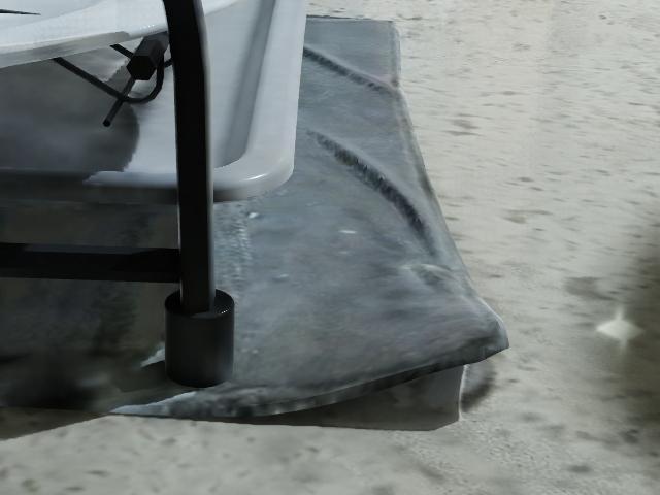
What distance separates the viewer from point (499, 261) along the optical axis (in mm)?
395

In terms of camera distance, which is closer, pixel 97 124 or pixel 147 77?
pixel 147 77

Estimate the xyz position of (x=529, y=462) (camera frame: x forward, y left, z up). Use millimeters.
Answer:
(289, -49, -52)

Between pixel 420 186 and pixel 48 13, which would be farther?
pixel 420 186

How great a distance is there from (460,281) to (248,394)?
9.5 centimetres

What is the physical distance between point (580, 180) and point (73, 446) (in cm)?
25.4

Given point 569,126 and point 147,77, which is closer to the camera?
point 147,77

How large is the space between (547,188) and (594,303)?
99mm

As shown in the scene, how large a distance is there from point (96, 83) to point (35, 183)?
3.2 cm

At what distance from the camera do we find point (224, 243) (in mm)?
393

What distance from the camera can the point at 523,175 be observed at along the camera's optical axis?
471 mm

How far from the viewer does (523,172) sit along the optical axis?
474 mm

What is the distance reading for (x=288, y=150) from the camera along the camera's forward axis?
33.5cm

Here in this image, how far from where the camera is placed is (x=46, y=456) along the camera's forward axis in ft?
0.926

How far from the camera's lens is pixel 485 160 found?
486mm

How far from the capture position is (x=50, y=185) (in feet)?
1.004

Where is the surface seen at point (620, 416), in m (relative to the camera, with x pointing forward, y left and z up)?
(0.310, -0.076, -0.044)

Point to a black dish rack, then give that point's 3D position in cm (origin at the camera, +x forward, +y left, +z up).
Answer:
(197, 338), at (30.3, 3.4, -2.3)
